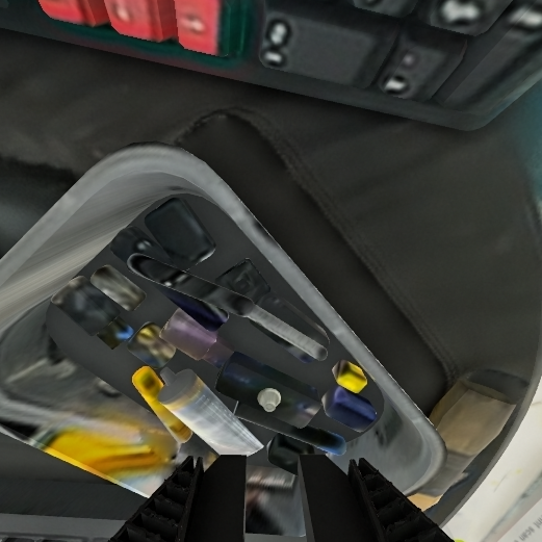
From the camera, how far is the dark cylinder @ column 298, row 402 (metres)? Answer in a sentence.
The camera sees the dark cylinder @ column 298, row 402 at a depth of 0.121 meters.
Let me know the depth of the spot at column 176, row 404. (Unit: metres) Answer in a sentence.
The range from the camera to the spot at column 176, row 404 is 0.108 meters.
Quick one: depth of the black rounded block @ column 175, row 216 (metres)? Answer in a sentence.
The black rounded block @ column 175, row 216 appears at a camera distance of 0.089 meters.
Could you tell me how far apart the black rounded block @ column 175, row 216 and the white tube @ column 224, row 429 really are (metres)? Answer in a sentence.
In the real scene, the black rounded block @ column 175, row 216 and the white tube @ column 224, row 429 are separated by 0.105 meters, point to point.
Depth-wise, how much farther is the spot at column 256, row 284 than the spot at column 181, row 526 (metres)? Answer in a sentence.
The spot at column 256, row 284 sits deeper in the scene than the spot at column 181, row 526, by 0.046 meters.
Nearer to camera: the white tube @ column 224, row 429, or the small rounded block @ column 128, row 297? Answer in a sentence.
Measured from the camera, the closer of the white tube @ column 224, row 429 and the small rounded block @ column 128, row 297 is the small rounded block.
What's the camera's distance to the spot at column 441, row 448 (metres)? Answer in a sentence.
The estimated depth of the spot at column 441, row 448 from the camera is 0.111 meters.
